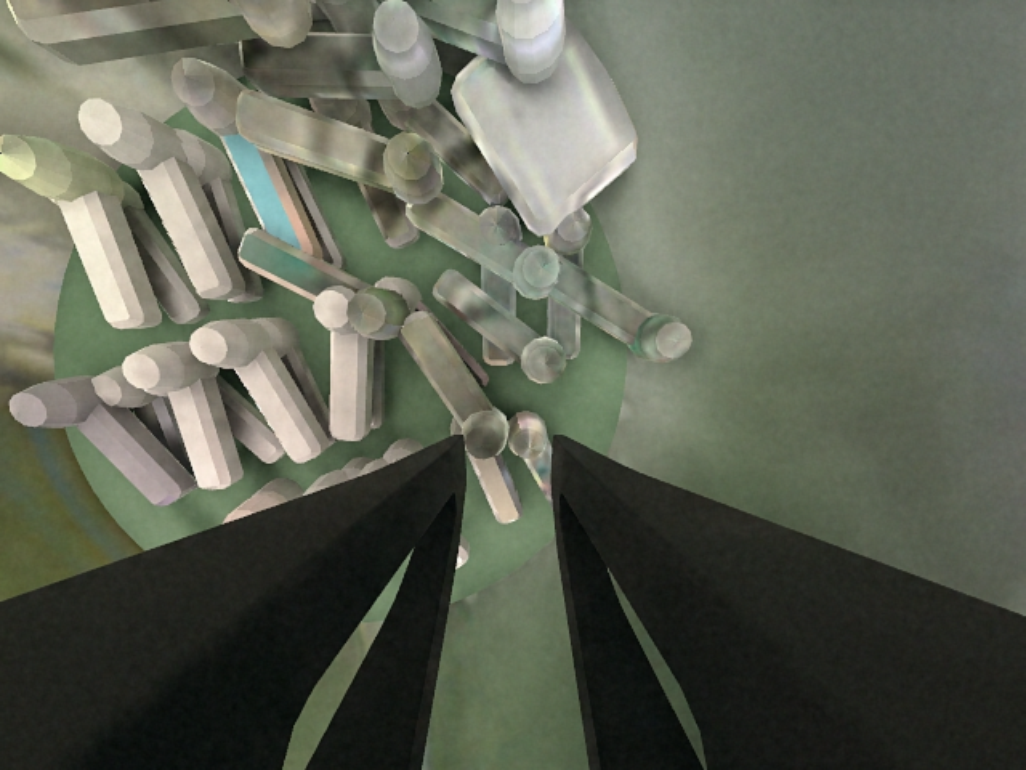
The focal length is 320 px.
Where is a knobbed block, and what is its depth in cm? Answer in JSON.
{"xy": [416, 332], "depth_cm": 9.1}
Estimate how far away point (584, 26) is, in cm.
7.6
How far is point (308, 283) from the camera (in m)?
0.088
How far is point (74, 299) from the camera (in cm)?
10.9
